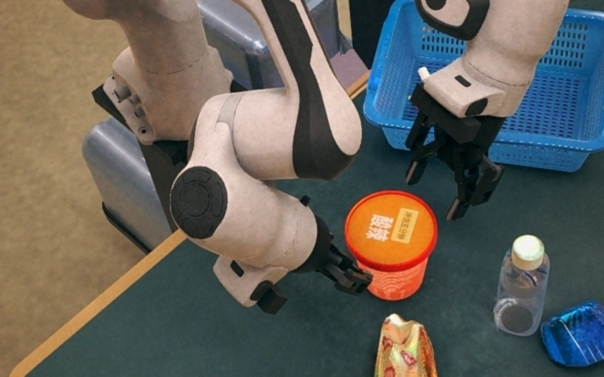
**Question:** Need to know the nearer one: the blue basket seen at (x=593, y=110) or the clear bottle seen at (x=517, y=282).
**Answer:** The clear bottle

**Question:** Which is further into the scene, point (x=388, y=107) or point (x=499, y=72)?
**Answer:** Point (x=388, y=107)

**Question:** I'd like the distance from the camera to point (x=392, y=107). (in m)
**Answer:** 1.50m

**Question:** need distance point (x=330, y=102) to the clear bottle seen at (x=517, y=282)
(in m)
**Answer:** 0.37m

